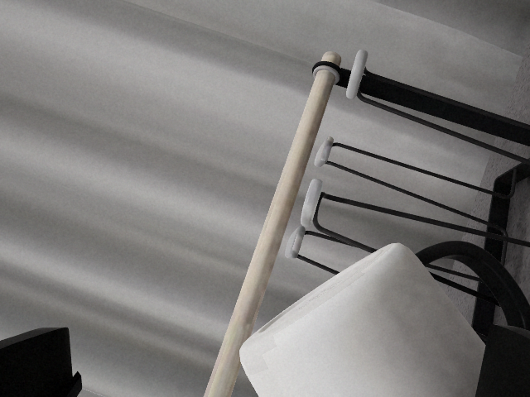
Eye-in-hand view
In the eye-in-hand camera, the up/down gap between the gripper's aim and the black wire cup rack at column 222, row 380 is 68mm down.
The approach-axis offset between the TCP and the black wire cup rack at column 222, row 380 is 89mm.
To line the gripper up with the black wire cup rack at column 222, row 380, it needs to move 23mm to the left.
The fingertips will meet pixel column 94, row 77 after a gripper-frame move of 188mm to the left, 111mm up and 365mm forward.
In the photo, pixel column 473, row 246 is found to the right of the gripper.
